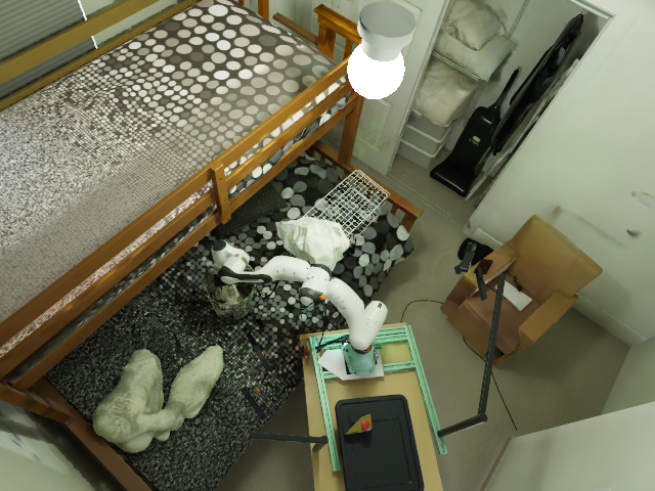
The camera's distance to the spot at pixel (276, 402) is greater than its distance to the cream fleece blanket seen at (117, 420) by 0.49 metres.
The real-world distance between the white cloth seen at (324, 235) and the white flat rectangle seen at (510, 294) is approximately 1.55 metres.
Between the spot at pixel (277, 451) and the white cloth seen at (324, 235), the one lying at greater depth is the spot at pixel (277, 451).
Of the spot at pixel (516, 344) and the spot at pixel (350, 98), nearest the camera position is the spot at pixel (350, 98).
Looking at the white flat rectangle seen at (510, 294) and the spot at pixel (556, 434), the camera sits closer to the spot at pixel (556, 434).
The direct distance between the cream fleece blanket seen at (117, 420) and the spot at pixel (350, 98) works out to 1.92 metres.
As the crow flies, the spot at pixel (556, 434) to the spot at pixel (277, 451) is 1.65 metres.
